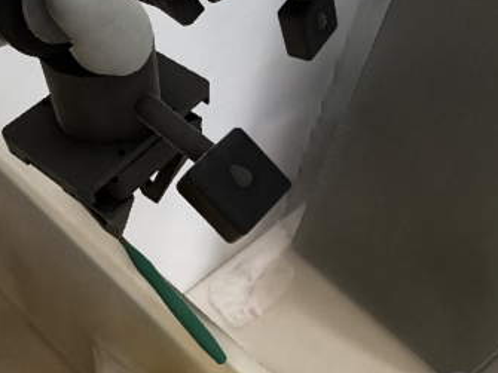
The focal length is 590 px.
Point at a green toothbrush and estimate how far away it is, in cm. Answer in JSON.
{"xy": [137, 257], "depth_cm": 44.7}
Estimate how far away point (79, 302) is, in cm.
54.2
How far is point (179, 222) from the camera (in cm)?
117.1
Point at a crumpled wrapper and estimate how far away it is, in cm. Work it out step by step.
Position in the image: (254, 293)
Opposite edges: (234, 267), (268, 305)
Size in pixels = √((268 - 234)² + (305 - 267)²) = 51 px
Actual size ≈ 13.8 cm
Distance from the camera = focal length × actual size / size in pixels = 590 × 13.8 / 51 = 159.6 cm
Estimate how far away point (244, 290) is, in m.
1.50
